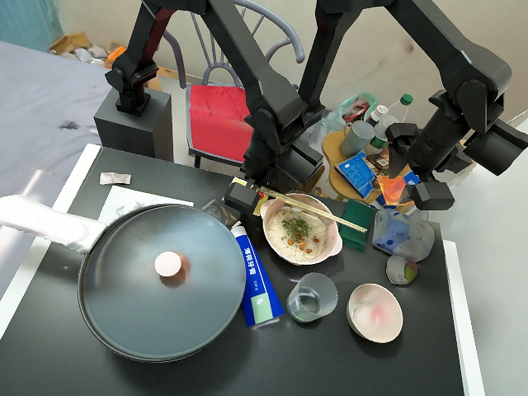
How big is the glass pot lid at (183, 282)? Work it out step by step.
Actual span ≈ 23.8 cm
Opposite edges: (82, 282), (245, 282)
Span in the image = 245 − 82 = 163 px
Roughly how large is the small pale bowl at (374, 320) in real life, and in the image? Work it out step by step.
Actual span ≈ 10.7 cm
Opposite edges: (348, 300), (401, 326)
Span in the image = √((401 − 348)² + (326 − 300)²) = 59 px
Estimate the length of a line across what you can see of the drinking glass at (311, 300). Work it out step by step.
Actual span ≈ 7.0 cm
Opposite edges: (301, 278), (320, 317)
Span in the image = √((320 − 301)² + (317 − 278)²) = 43 px
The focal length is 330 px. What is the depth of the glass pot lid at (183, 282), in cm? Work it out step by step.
Distance from the camera = focal length × actual span ÷ span in the image = 330 × 23.8 ÷ 163 = 48.2 cm
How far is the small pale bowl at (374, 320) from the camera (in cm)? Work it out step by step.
Distance from the camera = focal length × actual span ÷ span in the image = 330 × 10.7 ÷ 59 = 59.8 cm
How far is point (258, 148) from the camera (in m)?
0.56
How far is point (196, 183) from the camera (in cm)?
73.6
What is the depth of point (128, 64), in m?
0.66
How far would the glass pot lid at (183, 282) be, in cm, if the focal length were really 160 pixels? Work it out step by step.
Distance from the camera = focal length × actual span ÷ span in the image = 160 × 23.8 ÷ 163 = 23.4 cm
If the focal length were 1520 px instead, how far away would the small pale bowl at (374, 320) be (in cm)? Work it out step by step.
Distance from the camera = focal length × actual span ÷ span in the image = 1520 × 10.7 ÷ 59 = 275.7 cm
